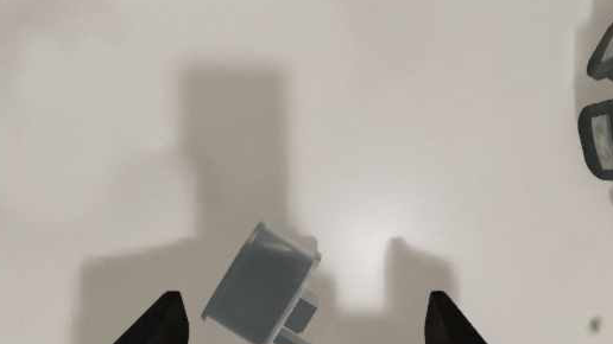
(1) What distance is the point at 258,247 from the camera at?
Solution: It's roughly 136 mm from the lens.
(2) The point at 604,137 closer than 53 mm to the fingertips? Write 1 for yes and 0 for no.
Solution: 0
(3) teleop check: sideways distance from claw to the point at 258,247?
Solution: I'd say 13 mm to the left.
